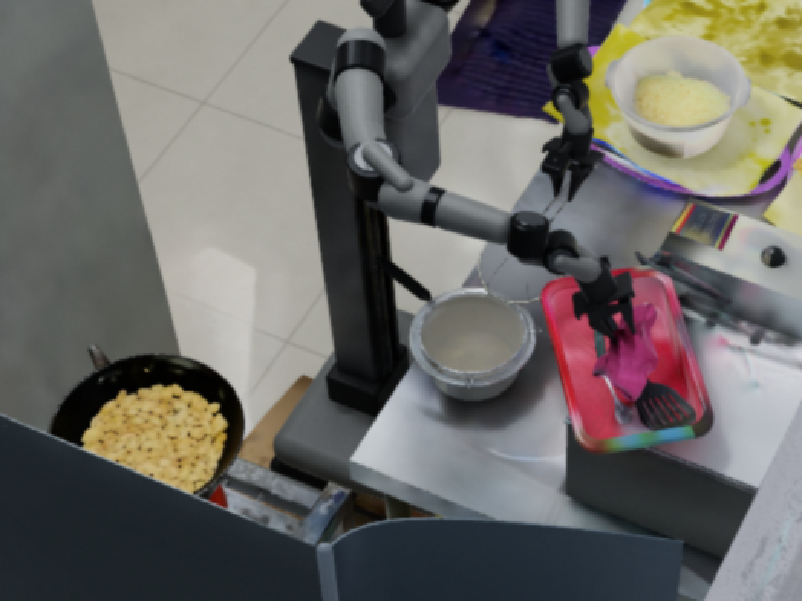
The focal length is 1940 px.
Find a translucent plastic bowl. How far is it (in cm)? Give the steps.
Position in the image: (646, 58)
Edge pixels: (627, 126), (734, 57)
Apparent size = sqrt((734 - 627)^2 + (126 - 57)^2) = 127 px
Physical size: about 26.1 cm
Distance from the camera = focal length * physical size / apparent size = 1940 * 26.1 / 127 = 398.7 cm
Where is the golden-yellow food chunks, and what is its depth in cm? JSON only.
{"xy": [110, 409], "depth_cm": 345.1}
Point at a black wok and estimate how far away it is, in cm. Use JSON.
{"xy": [167, 373], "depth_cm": 346.7}
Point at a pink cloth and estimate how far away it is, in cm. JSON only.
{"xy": [634, 367], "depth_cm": 315.6}
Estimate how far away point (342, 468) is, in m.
4.23
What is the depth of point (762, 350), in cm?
332.5
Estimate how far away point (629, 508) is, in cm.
337.1
